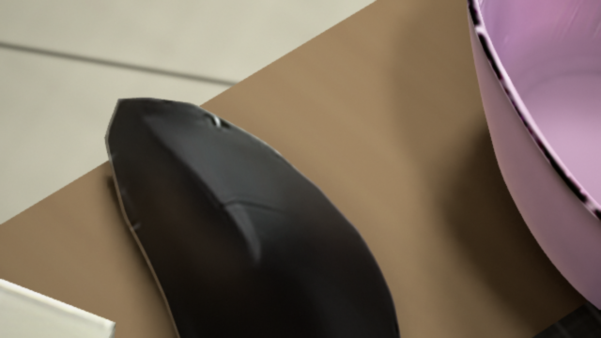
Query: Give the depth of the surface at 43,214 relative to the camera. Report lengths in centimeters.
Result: 74.4
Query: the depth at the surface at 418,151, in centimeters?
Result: 77.1
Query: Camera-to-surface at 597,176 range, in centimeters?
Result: 76.9
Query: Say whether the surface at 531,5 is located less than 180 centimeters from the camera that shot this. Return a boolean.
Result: true
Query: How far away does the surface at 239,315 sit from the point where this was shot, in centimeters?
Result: 70.5
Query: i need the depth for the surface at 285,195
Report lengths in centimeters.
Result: 69.9
